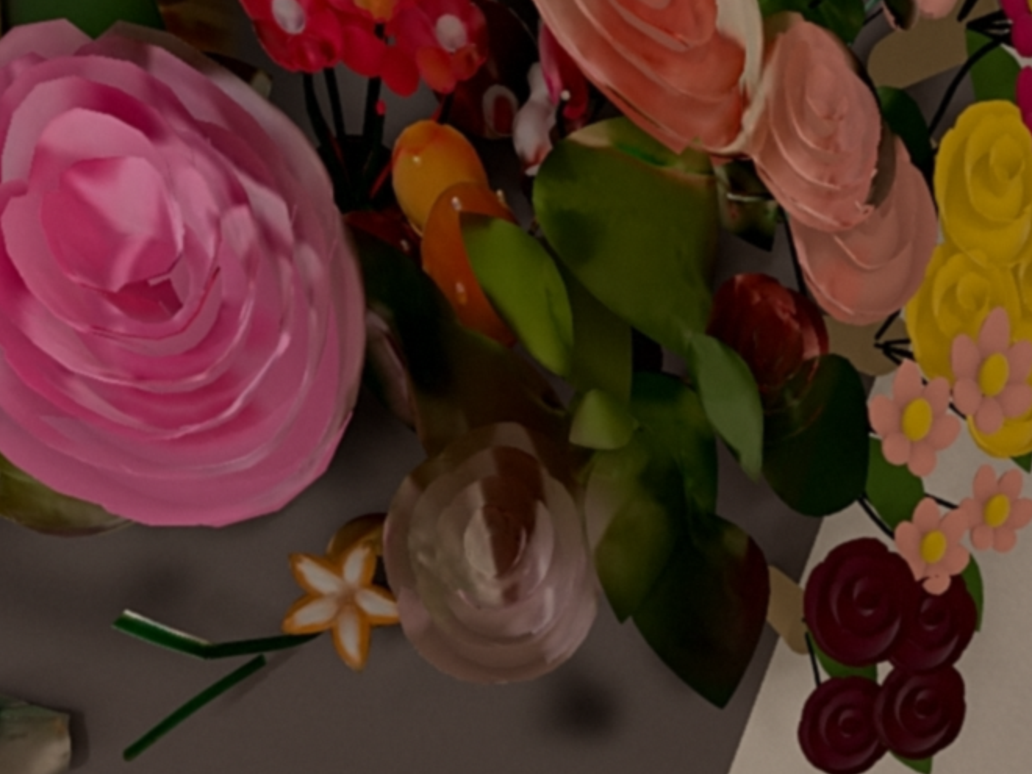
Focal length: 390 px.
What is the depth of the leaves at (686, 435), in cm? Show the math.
Real size ~ 17.3 cm
Opposite edges: (636, 626), (728, 280)
Size in the image = sqrt((728 - 636)**2 + (626 - 280)**2) = 358 px
Distance = focal length * real size / size in the image = 390 * 17.3 / 358 = 18.8 cm
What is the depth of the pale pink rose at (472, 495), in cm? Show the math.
Real size ~ 8.4 cm
Opposite edges: (389, 509), (576, 478)
Size in the image = sqrt((576 - 389)**2 + (509 - 478)**2) = 190 px
Distance = focal length * real size / size in the image = 390 * 8.4 / 190 = 17.2 cm
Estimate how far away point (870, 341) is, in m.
0.299
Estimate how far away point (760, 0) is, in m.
0.142
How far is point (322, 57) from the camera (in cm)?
15.6
